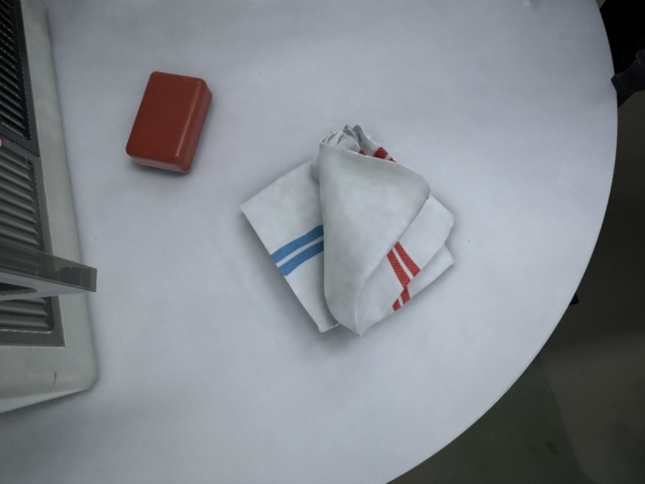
Question: Could you tell me how long the red rectangular block is in the real world? I need it in millimetres.
Answer: 101 mm

Question: how far apart the red rectangular block @ (x=171, y=147) and the white towel @ (x=369, y=249)
I need it in millimetres.
Answer: 251 mm

Question: please estimate depth for the white towel @ (x=369, y=249)
I need it in millimetres.
Answer: 354 mm

